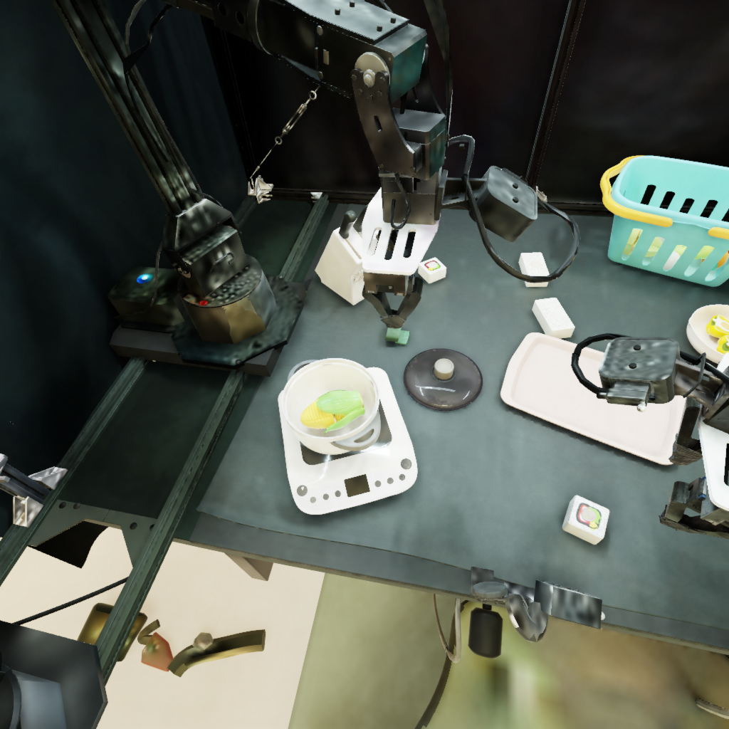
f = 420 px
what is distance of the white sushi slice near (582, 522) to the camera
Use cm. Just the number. 45.9
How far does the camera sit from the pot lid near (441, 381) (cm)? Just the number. 60.1
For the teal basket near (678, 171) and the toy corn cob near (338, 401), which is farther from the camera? teal basket
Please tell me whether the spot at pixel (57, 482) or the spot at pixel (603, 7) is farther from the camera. spot at pixel (603, 7)
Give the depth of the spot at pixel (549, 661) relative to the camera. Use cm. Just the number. 58.1
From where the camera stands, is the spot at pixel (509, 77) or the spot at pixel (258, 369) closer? spot at pixel (258, 369)
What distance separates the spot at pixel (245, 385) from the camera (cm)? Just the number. 63.8
